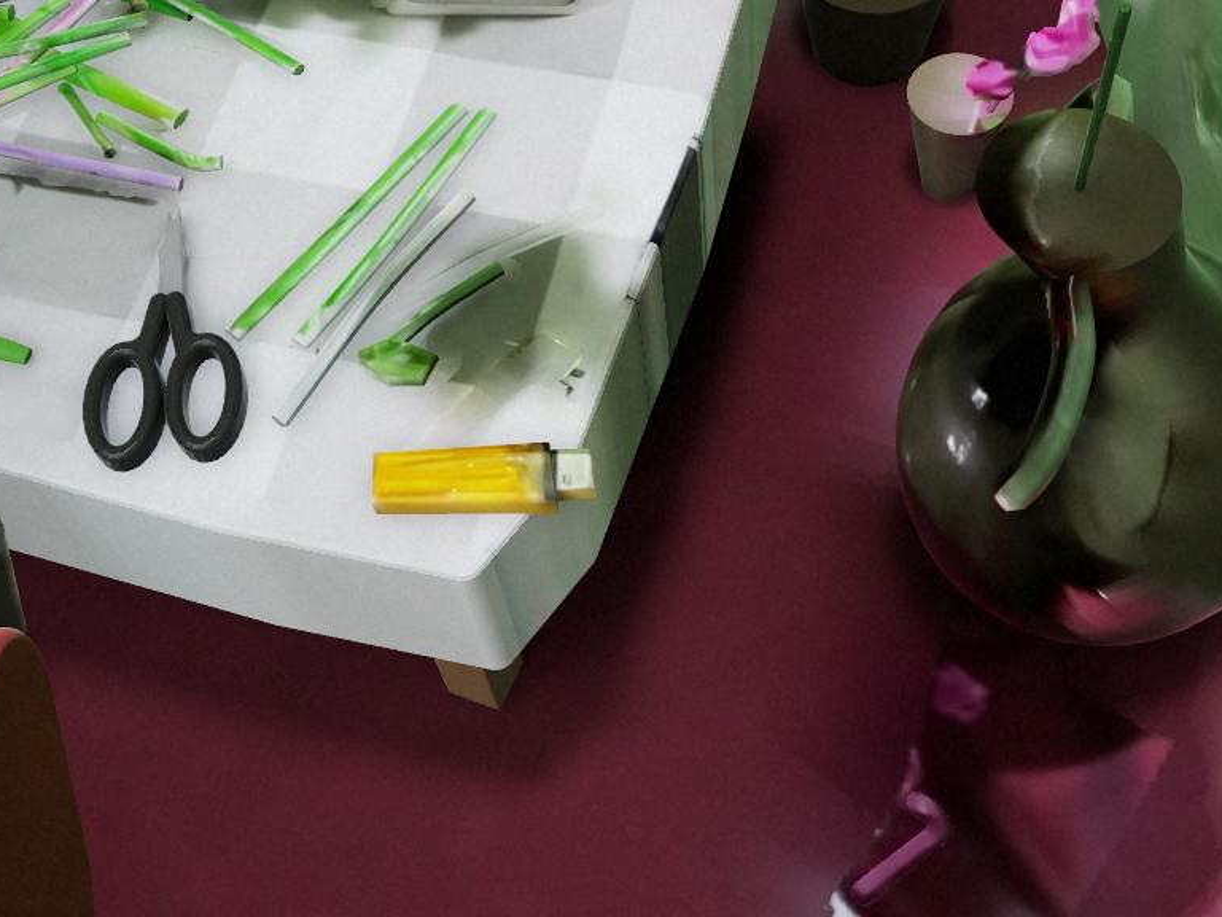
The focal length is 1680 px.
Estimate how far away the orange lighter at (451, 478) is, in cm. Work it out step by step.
Actual size ≈ 8.2 cm
Opposite edges: (372, 478), (595, 478)
Size in pixels = 595 - 372 = 223 px
Distance = focal length * actual size / size in pixels = 1680 * 8.2 / 223 = 61.8 cm
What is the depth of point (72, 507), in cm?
64.9
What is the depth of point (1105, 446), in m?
0.691
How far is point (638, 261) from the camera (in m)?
0.676
